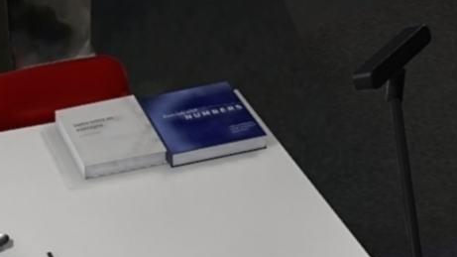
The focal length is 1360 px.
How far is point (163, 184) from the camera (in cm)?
279.0
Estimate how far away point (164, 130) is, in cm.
290.3
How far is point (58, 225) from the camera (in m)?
2.682
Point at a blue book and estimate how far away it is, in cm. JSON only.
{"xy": [181, 130], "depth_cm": 289.9}
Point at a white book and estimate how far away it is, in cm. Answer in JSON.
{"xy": [110, 142], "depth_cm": 287.6}
